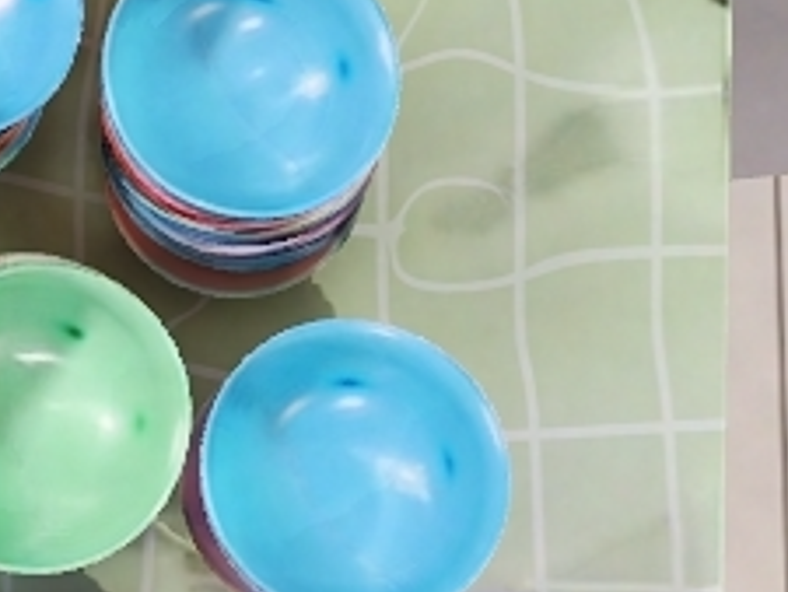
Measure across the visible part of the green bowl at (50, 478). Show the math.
Physical span: about 7.9 cm
Edge pixels: (38, 263), (38, 573)
Span in pixels = 573 - 263 = 310 px
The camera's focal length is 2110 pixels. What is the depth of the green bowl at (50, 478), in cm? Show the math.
Distance from the camera = focal length * physical span / span in pixels = 2110 * 7.9 / 310 = 53.8 cm
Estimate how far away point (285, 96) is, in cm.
56.1
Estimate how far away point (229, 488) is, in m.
0.533
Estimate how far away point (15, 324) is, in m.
0.553
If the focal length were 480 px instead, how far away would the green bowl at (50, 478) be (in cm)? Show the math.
Distance from the camera = focal length * physical span / span in pixels = 480 * 7.9 / 310 = 12.2 cm
